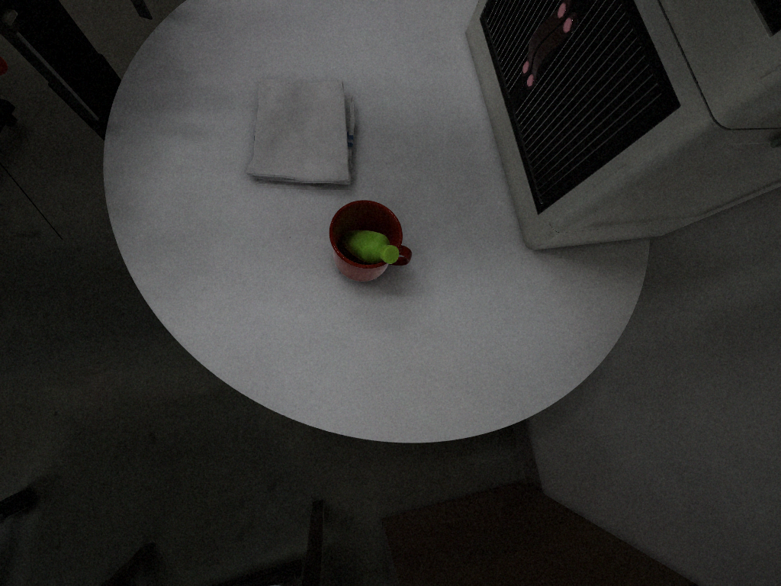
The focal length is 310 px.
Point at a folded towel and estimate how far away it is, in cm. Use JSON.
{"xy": [288, 151], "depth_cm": 45.8}
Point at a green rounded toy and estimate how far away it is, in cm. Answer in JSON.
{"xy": [368, 250], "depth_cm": 37.3}
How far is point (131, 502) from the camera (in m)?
0.930
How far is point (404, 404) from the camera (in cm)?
41.8
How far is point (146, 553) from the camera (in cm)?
87.5
